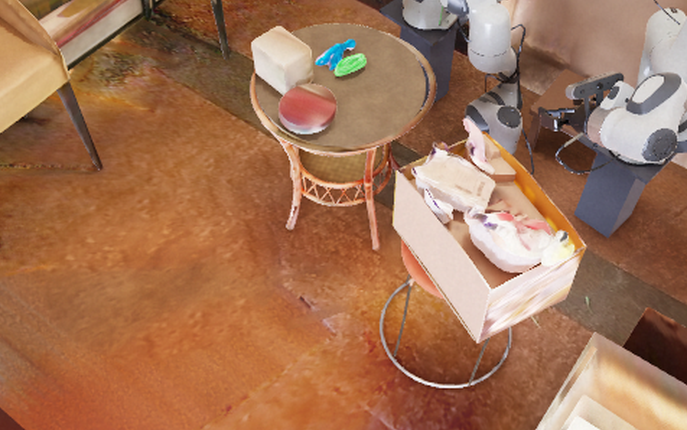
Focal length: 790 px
10 ft — is the spot at x=521, y=224 closer than that to the camera? (yes/no)

Yes.

So how far away from us is the off-white block at x=269, y=49 in this picture?

6.6 ft.

How far is the spot at x=12, y=25 away from the red tin at x=313, y=110?

3.1 ft.

If I'm looking through this camera, how far away is the red stool at x=420, y=273?

6.2 ft.

Tell me how far into the scene the rattan table at x=375, y=107 sits, measured from the camera.

6.8 ft.

how far away is the red tin at x=313, y=110 from the camera in this shot

6.5 ft.

